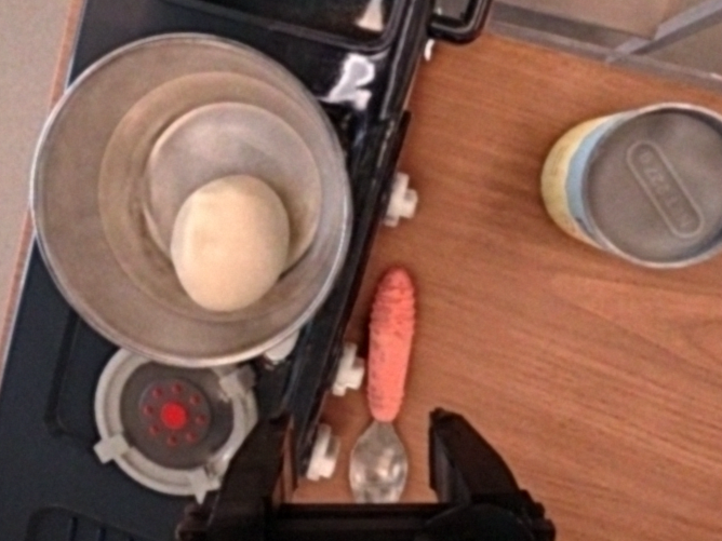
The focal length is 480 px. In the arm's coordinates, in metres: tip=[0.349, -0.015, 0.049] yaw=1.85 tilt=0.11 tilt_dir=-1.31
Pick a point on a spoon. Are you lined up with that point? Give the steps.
Spoon: pixel (388, 326)
Spot straight below the gripper: (371, 356)
Offset right in the image ≈ 0.008 m
Offset up in the image ≈ 0.017 m
Image right, in the arm's axes = (cos(yaw), sin(yaw)) = (cos(1.85), sin(1.85)) = (-0.276, 0.961)
Image up, in the arm's axes = (-sin(yaw), cos(yaw)) = (-0.961, -0.276)
Move = offset right × image right + offset up × image up = 0.008 × (-0.276, 0.961) + 0.017 × (-0.961, -0.276) = (-0.019, 0.003) m
New position = tip + move = (0.349, -0.015) + (-0.019, 0.003) = (0.330, -0.012) m
Length of the move = √((-0.019)² + 0.003²) = 0.019 m
Lined up (within 0.02 m)? 0.019 < 0.02, so yes
